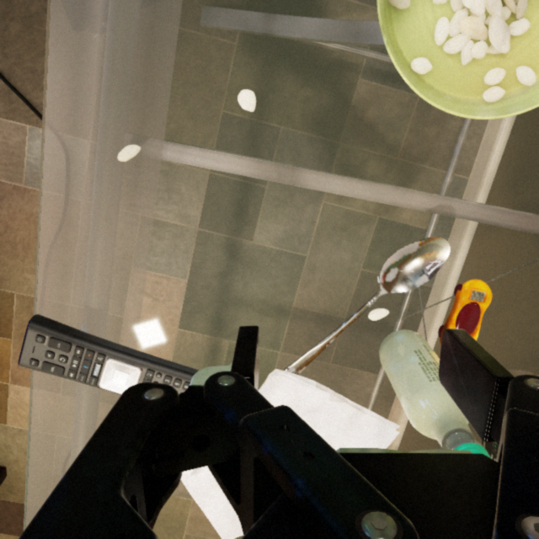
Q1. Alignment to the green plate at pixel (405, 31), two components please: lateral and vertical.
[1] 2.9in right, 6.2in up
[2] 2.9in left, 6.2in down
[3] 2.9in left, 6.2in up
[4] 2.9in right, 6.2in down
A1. 1

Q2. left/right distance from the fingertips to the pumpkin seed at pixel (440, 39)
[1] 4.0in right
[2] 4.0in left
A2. 1

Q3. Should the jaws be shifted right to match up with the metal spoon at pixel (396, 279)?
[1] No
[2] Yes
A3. 2

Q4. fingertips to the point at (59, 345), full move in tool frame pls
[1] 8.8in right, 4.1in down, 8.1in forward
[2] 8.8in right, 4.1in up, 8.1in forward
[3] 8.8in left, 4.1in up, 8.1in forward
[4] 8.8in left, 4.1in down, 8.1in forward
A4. 4

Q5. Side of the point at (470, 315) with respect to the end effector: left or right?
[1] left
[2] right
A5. 2

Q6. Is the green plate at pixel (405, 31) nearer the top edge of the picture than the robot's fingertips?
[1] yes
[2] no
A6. 1

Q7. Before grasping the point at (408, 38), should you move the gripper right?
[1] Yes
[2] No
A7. 1

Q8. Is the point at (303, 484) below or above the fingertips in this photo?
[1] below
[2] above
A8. 1

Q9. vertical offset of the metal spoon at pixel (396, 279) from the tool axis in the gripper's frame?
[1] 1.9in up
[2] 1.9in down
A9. 2

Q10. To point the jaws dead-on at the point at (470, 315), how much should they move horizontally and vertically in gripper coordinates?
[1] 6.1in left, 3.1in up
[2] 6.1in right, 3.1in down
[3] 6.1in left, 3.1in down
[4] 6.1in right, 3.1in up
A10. 2

